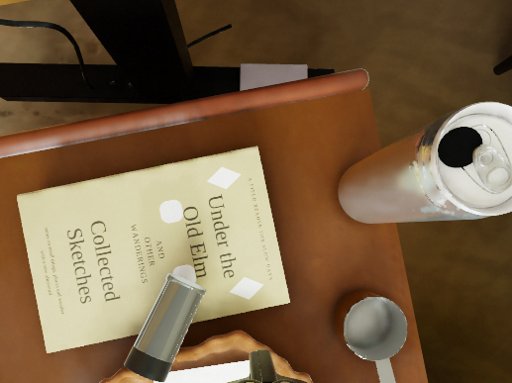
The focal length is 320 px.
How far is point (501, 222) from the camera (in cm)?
75.5
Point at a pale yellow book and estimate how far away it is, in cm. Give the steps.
Pixel: (156, 225)
Edge pixels: (31, 274), (274, 224)
Apparent size = sqrt((274 - 31)^2 + (274 - 224)^2) = 248 px
True size ≈ 20.6 cm
Depth = focal length * true size / apparent size = 320 * 20.6 / 248 = 26.6 cm
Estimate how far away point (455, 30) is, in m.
0.76
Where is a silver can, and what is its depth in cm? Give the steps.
Pixel: (412, 169)
Edge pixels: (426, 124), (457, 219)
Apparent size = sqrt((457 - 426)^2 + (219 - 124)^2) = 100 px
True size ≈ 5.1 cm
Depth = focal length * true size / apparent size = 320 * 5.1 / 100 = 16.3 cm
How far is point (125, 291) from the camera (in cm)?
26.5
